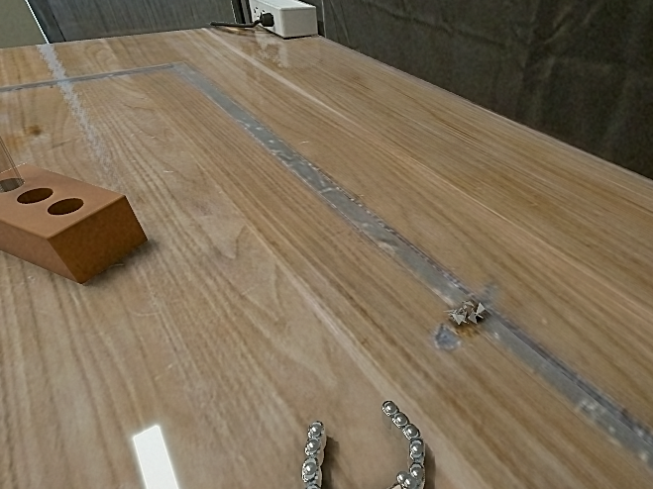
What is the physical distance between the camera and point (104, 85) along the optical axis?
1.975 feet

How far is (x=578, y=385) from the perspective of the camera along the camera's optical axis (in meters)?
0.183

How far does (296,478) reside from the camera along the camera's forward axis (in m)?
0.169

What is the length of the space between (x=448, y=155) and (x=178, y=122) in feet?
0.992

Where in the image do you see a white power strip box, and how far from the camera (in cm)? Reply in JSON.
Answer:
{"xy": [284, 18], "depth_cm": 75.8}

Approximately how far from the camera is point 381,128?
1.502 ft

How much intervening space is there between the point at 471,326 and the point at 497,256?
7.3 centimetres

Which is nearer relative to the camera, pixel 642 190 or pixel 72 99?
pixel 642 190

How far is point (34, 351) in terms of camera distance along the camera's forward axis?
9.66 inches

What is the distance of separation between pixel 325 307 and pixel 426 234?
0.104 meters

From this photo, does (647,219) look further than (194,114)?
No

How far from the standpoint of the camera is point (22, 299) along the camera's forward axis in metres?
0.281

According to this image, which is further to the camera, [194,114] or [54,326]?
[194,114]

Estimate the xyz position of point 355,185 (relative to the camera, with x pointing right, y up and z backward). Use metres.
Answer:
(0.031, 0.051, -0.362)

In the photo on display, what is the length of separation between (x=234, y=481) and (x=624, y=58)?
1.496 feet

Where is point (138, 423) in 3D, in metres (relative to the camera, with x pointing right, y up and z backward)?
(-0.087, -0.087, -0.202)

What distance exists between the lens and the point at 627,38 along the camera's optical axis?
1.097ft

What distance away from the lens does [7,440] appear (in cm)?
20.4

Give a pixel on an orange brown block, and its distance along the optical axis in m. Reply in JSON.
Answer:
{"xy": [85, 225], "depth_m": 0.279}
